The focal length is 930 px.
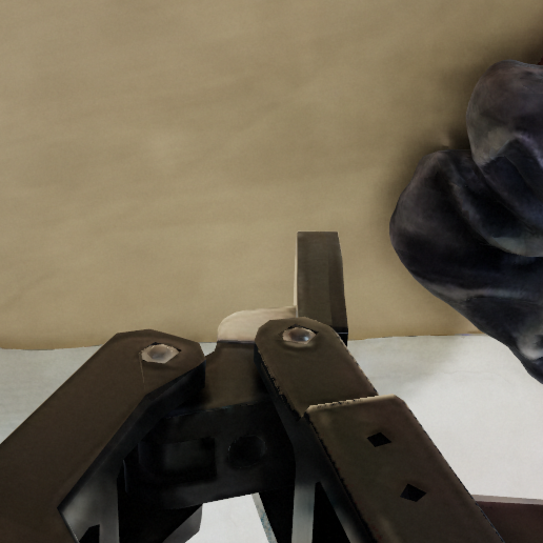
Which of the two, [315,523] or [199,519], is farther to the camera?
[199,519]

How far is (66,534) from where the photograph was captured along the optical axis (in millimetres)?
90

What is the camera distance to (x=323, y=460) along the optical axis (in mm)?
98

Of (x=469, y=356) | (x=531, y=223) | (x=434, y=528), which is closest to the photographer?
(x=434, y=528)

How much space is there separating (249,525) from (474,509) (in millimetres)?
219

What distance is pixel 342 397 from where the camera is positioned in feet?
0.37

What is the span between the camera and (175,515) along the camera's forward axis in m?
0.13

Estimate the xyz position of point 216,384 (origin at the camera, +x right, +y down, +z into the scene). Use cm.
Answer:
(-0.7, 1.5, 12.5)

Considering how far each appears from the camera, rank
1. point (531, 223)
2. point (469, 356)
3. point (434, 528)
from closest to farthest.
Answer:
point (434, 528), point (531, 223), point (469, 356)

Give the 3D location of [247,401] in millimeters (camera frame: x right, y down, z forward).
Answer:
(-3, 17, 121)

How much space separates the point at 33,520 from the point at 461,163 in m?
0.12

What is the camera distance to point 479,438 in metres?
0.27

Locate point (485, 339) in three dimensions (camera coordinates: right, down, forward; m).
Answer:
(0.054, 0.017, 0.237)

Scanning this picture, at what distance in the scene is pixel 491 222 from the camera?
182mm

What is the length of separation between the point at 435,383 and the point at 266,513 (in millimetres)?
130

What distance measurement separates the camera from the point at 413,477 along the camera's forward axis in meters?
0.09

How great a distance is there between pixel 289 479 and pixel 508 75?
0.262 feet

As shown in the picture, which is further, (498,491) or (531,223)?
(498,491)

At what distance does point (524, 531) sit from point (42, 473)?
5.0cm

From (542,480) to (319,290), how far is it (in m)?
0.17

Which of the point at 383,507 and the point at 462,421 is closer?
the point at 383,507

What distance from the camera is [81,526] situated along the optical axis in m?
0.10

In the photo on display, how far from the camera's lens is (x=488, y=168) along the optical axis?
0.577 feet
